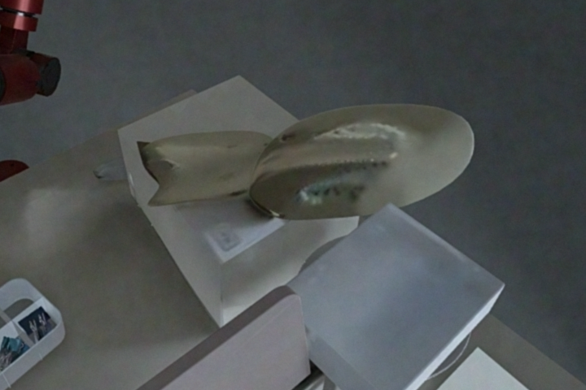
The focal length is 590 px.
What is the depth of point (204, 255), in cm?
73.4
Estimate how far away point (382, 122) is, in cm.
77.0
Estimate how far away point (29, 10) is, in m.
0.926
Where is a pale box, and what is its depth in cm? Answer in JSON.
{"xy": [381, 295], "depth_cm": 57.8}
